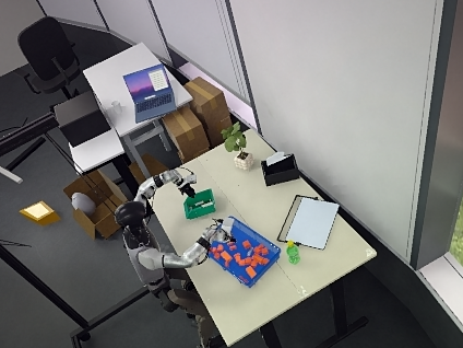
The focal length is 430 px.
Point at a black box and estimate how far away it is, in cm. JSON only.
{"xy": [272, 177], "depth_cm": 239.5}
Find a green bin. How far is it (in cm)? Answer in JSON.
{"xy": [188, 201], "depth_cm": 245.7}
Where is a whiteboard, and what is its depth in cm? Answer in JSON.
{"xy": [321, 218], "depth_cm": 220.6}
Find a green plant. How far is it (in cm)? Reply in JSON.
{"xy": [240, 159], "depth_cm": 252.6}
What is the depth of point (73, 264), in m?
3.45
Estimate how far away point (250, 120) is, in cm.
337.4
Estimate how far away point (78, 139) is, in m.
3.17
